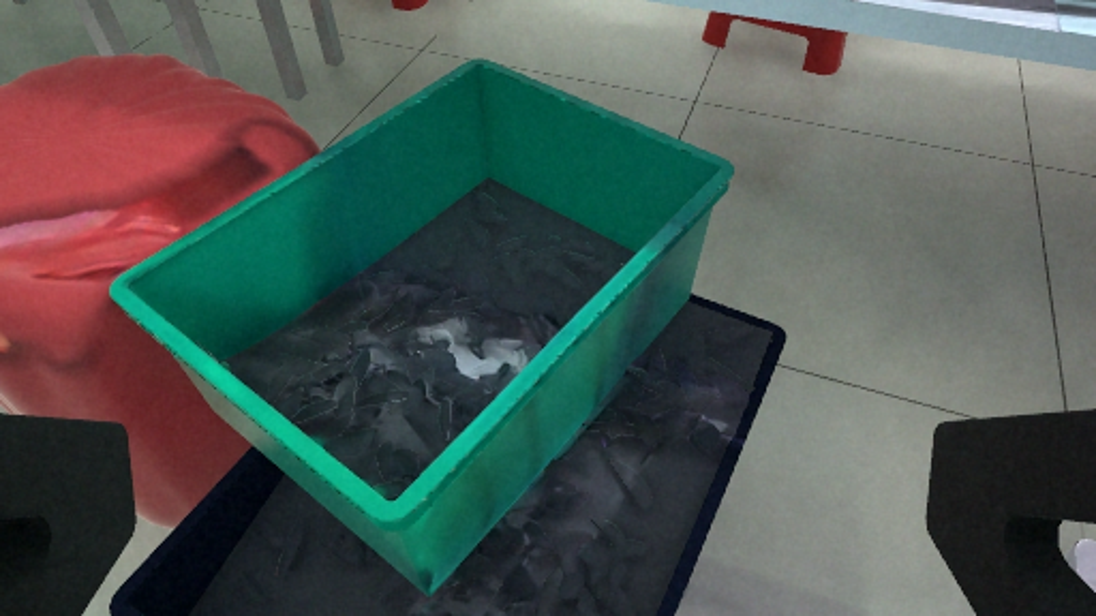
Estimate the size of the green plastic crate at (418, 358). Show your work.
True size ~ 57.2 cm
Opposite edges: (261, 452), (572, 94)
Size in pixels = sqrt((572 - 261)**2 + (452 - 94)**2) = 474 px
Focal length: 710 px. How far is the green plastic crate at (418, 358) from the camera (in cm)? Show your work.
Depth = focal length * true size / size in pixels = 710 * 57.2 / 474 = 85.7 cm
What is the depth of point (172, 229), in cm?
76.4
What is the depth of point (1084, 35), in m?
0.530
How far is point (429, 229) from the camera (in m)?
1.033
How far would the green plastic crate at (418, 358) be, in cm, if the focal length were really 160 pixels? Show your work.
Depth = focal length * true size / size in pixels = 160 * 57.2 / 474 = 19.3 cm
